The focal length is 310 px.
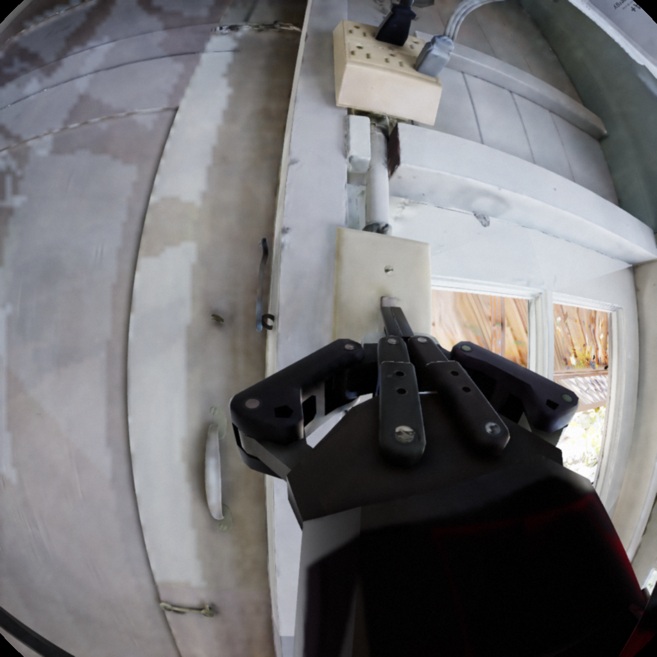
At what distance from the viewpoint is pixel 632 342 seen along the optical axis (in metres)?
0.29

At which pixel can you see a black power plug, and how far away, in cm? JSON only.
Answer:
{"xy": [398, 24], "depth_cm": 16.1}

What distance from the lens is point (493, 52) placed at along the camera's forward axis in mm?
303

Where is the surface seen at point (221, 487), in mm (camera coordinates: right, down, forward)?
(-92, 137, 230)

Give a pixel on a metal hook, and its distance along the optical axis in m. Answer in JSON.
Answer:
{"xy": [260, 285], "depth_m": 0.199}

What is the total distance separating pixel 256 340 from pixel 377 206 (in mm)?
141

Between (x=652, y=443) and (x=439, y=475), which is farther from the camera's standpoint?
(x=652, y=443)

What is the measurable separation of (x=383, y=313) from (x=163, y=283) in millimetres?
184

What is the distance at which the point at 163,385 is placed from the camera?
225 millimetres

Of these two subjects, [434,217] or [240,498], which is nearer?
[240,498]

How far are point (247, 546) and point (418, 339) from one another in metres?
0.25

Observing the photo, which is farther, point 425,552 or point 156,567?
point 156,567

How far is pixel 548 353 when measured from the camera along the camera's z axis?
0.26m

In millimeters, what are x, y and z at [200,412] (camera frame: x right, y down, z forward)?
(-104, 69, 231)

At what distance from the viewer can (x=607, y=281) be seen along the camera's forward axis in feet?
0.95

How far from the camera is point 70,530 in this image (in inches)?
7.62

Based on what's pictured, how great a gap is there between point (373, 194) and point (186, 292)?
0.548 ft

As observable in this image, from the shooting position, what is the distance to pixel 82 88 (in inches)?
8.78

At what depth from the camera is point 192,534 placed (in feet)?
0.71
